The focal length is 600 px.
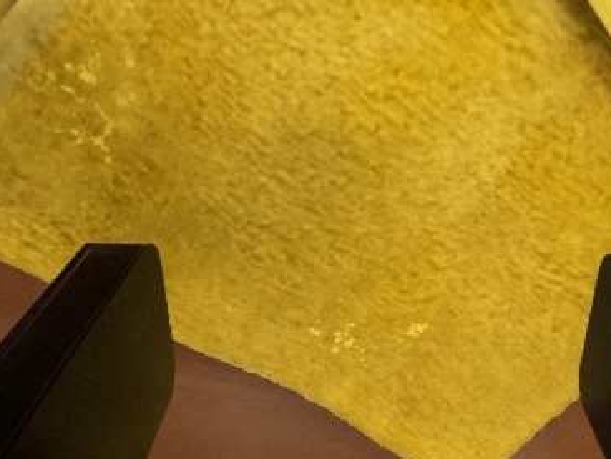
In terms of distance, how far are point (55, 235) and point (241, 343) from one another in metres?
0.051

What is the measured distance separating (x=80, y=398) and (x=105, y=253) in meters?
0.017

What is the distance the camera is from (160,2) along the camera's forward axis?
127mm

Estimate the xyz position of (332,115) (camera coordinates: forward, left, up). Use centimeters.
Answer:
(12.5, -0.6, 2.4)

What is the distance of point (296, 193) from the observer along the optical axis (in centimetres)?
13.3

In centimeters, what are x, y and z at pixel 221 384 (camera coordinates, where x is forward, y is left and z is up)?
(20.1, 2.6, -4.9)

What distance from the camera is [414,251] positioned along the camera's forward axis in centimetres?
14.7

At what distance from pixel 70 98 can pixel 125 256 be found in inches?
3.09

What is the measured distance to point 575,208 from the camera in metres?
0.133

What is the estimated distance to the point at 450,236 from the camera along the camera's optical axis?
0.145 meters

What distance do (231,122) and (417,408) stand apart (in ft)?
0.316

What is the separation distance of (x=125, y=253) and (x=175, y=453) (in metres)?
0.171

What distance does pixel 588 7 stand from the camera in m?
0.111

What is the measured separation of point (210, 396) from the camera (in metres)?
0.204

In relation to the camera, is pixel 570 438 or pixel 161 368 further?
pixel 570 438

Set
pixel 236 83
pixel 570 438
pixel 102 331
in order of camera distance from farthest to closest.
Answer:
1. pixel 570 438
2. pixel 236 83
3. pixel 102 331

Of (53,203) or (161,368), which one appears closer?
(161,368)

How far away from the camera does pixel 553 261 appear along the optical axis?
0.464 feet

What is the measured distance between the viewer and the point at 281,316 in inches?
5.99

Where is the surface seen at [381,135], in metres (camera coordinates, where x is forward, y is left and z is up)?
(0.125, -0.016, 0.020)

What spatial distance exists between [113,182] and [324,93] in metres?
0.052

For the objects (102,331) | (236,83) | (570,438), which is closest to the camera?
(102,331)
